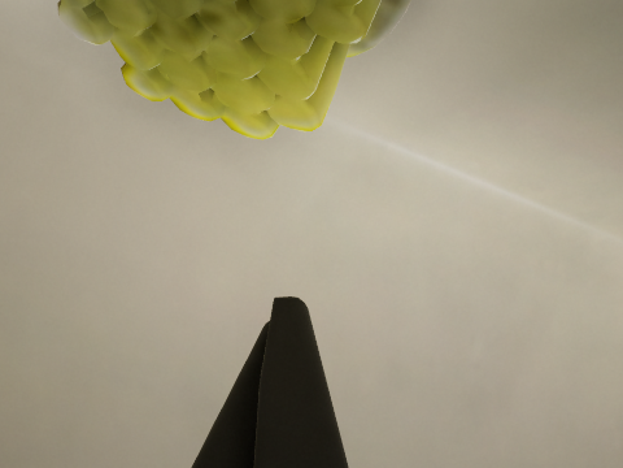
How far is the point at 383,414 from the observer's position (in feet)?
0.753

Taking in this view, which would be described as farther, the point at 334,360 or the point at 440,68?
the point at 334,360

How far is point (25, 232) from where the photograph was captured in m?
0.198

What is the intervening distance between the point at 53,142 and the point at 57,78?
0.59 inches

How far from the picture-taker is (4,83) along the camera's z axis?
198 mm

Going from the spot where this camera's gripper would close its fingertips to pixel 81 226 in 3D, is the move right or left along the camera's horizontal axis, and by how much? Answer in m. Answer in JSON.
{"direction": "left", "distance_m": 0.052}

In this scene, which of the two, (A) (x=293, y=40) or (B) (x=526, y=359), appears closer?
(A) (x=293, y=40)

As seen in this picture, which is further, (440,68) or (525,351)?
(525,351)

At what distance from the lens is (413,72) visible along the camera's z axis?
0.661 ft

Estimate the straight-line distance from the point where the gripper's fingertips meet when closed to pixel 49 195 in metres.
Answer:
0.119

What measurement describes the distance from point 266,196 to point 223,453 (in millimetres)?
150

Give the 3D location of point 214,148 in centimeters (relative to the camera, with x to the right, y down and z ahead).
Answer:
(-2.4, -2.2, 21.5)

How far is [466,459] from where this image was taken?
0.238 meters

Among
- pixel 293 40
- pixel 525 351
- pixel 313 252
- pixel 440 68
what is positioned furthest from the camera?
pixel 525 351

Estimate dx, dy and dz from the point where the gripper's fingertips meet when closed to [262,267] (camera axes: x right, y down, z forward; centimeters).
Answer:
(-1.0, -0.4, 12.0)

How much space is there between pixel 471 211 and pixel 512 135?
30mm

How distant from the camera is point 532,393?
0.820 ft

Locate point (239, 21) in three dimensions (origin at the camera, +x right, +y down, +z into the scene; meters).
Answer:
(-0.012, -0.036, 0.142)

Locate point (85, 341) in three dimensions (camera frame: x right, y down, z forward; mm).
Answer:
(-53, 25, 201)

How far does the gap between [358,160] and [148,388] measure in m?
0.080

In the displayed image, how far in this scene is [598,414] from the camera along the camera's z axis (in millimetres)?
259

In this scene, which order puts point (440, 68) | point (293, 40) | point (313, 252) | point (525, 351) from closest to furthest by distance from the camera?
point (293, 40), point (440, 68), point (313, 252), point (525, 351)

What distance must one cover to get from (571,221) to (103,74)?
0.459 feet

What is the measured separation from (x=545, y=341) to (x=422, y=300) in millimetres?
45

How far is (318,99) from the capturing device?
0.163 m

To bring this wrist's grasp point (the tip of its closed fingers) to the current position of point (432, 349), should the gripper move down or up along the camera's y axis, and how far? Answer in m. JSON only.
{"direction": "down", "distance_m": 0.020}

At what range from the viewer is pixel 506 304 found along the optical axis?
248 mm
